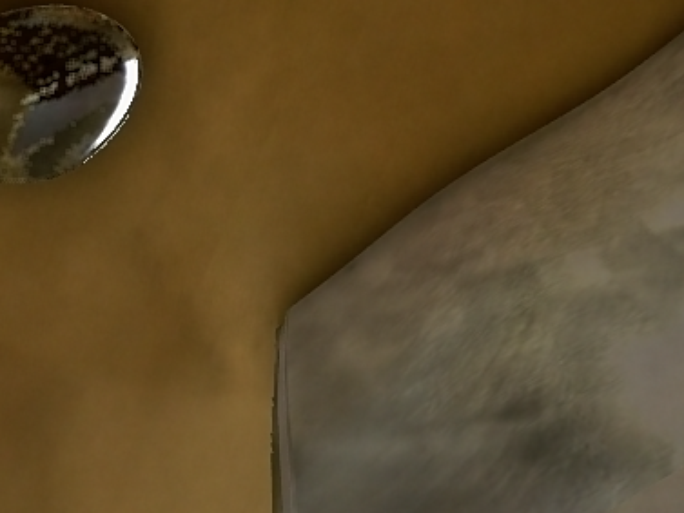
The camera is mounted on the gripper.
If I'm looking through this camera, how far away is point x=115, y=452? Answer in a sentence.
The depth is 33.5 cm.
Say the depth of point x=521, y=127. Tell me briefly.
Around 30.1 cm.
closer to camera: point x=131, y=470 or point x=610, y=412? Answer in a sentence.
Point x=610, y=412 is in front.
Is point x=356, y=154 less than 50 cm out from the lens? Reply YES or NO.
YES.
